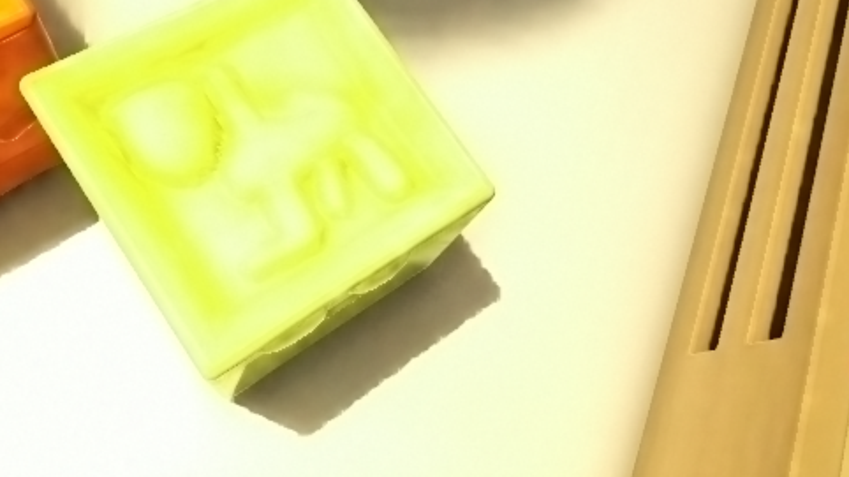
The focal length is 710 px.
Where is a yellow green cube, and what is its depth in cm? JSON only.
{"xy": [231, 122], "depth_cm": 11.1}
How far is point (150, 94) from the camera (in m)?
0.108
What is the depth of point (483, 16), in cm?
18.8
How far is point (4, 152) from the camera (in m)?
0.140
